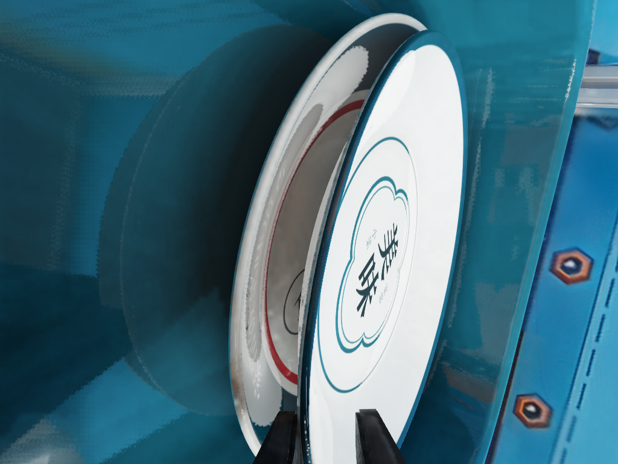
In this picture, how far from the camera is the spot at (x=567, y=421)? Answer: 18.8 inches
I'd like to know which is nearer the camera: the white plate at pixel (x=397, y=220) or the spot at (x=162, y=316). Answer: the spot at (x=162, y=316)
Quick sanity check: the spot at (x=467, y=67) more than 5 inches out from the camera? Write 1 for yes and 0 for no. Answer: 1
